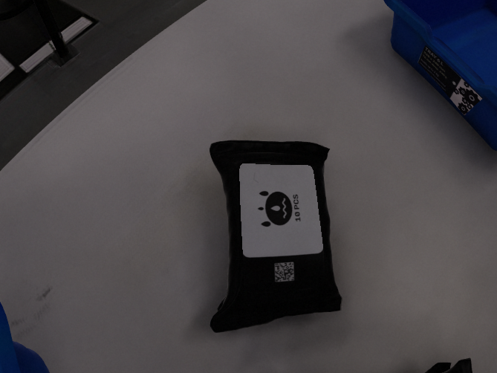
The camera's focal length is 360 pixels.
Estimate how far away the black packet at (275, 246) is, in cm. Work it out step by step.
Actual span: about 13.0 cm
Endpoints: (275, 141), (276, 319)
Apparent span = sqrt((276 - 275)^2 + (319 - 141)^2) = 178 px
Distance from the camera = focal length * actual span / apparent span = 360 * 13.0 / 178 = 26.3 cm
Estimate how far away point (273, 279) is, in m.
0.227
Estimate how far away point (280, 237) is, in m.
0.234
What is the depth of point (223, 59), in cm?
39.3
